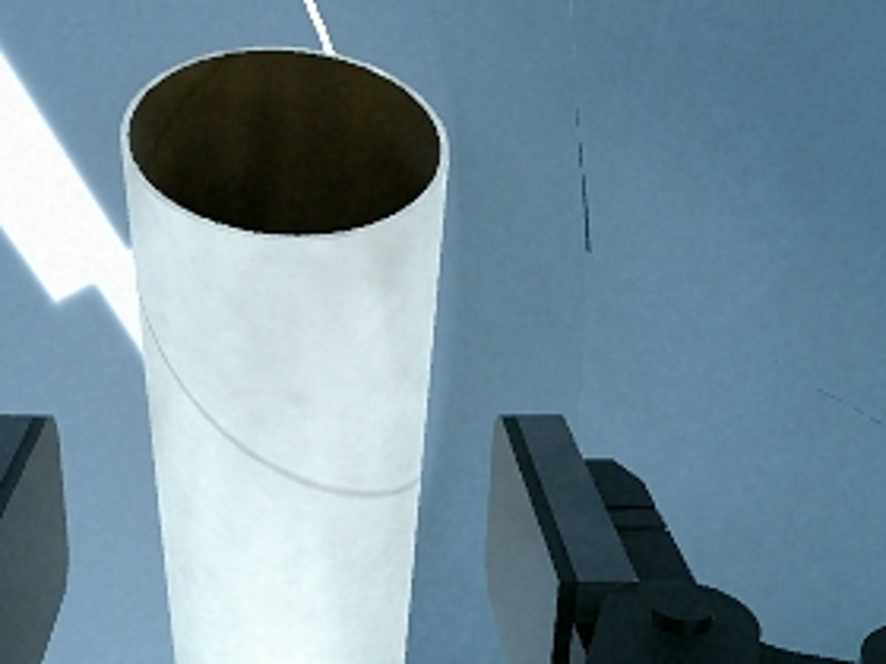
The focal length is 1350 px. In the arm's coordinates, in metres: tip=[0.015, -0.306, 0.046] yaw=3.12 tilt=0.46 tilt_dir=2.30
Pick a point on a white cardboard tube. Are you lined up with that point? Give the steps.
White cardboard tube: at (289, 156)
Spot straight below the gripper: (210, 361)
Offset right in the picture: about 0.022 m
Offset up in the picture: about 0.003 m
Picture right, in the arm's axes = (cos(yaw), sin(yaw)) = (cos(3.12), sin(3.12)) = (-1.000, 0.022)
Picture up, in the arm's axes = (-sin(yaw), cos(yaw)) = (-0.022, -1.000)
Move = offset right * picture right + offset up * picture up = 0.022 * (-1.000, 0.022) + 0.003 * (-0.022, -1.000) = (-0.022, -0.003) m
Goal = tip + move = (0.015, -0.306) + (-0.022, -0.003) = (-0.007, -0.309) m
Length of the move = sqrt((-0.022)^2 + (-0.003)^2) = 0.022 m
Lined up (within 0.02 m)? 0.022 >= 0.02, so no
